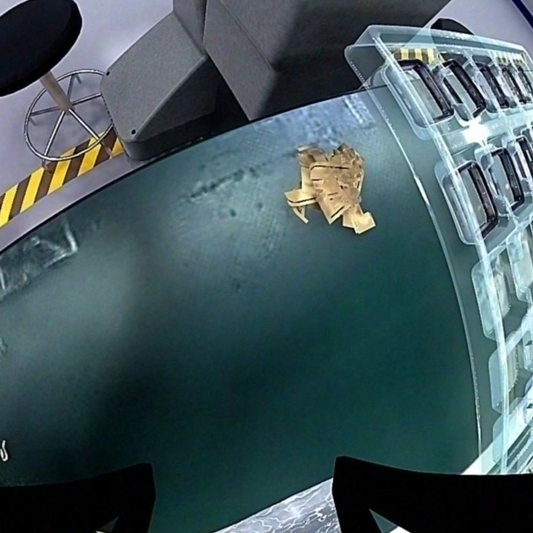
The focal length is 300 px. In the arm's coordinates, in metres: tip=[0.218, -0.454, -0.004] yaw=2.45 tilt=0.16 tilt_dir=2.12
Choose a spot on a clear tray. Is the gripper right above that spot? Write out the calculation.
Clear tray: pixel (530, 313)
Going straight down, the gripper lands at: (222, 402)
Offset right in the image ≈ 0.231 m
Offset up in the image ≈ 0.032 m
Image right, in the arm's axes = (cos(yaw), sin(yaw)) = (cos(2.45), sin(2.45)) = (-0.770, 0.638)
Image up, in the arm's axes = (-sin(yaw), cos(yaw)) = (-0.638, -0.770)
Move = offset right * image right + offset up * image up = 0.231 * (-0.770, 0.638) + 0.032 * (-0.638, -0.770) = (-0.198, 0.123) m
Target = tip + move = (0.218, -0.454) + (-0.198, 0.123) = (0.020, -0.331) m
Distance to move = sqrt((-0.198)^2 + 0.123^2) = 0.233 m
Lined up (within 0.02 m)? 0.233 >= 0.02, so no
